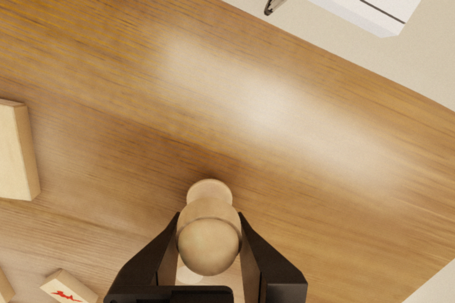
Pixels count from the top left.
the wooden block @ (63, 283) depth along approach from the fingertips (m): 0.050
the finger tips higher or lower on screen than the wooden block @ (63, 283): higher
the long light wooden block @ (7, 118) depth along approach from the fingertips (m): 0.015
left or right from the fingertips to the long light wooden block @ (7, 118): left
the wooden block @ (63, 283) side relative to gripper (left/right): left
